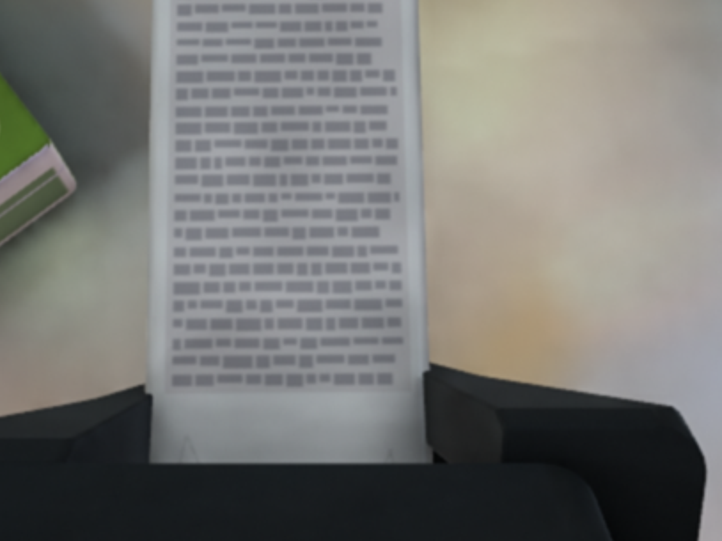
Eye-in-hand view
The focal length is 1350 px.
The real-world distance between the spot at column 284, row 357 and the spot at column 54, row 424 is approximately 45 mm.
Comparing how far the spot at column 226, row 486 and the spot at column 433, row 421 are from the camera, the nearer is the spot at column 226, row 486.
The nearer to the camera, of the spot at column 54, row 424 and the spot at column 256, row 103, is the spot at column 54, row 424.
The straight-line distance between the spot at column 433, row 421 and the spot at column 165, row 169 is 52 mm.
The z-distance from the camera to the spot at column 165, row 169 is 188 mm.
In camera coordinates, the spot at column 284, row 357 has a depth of 183 mm.
